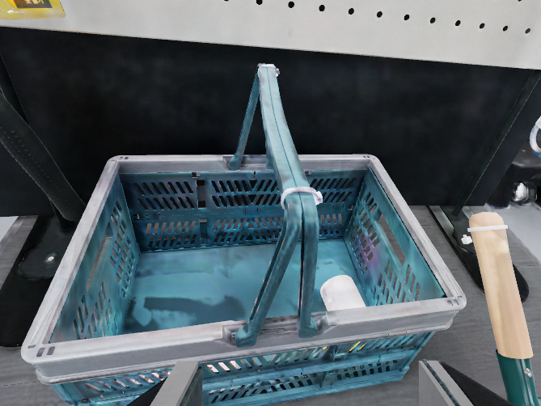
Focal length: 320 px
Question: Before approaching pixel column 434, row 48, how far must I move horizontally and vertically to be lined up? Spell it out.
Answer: Right: one hundred forty-six millimetres / up: two hundred one millimetres

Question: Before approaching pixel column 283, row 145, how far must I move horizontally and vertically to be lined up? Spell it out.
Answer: Left: ten millimetres / up: eighty-four millimetres

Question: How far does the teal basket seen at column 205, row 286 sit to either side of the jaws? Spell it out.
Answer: Left: one hundred eleven millimetres

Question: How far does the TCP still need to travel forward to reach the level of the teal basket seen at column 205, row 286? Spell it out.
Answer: Two hundred ninety-one millimetres

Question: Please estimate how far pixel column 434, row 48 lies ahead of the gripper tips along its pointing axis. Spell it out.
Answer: Two hundred thirty-seven millimetres

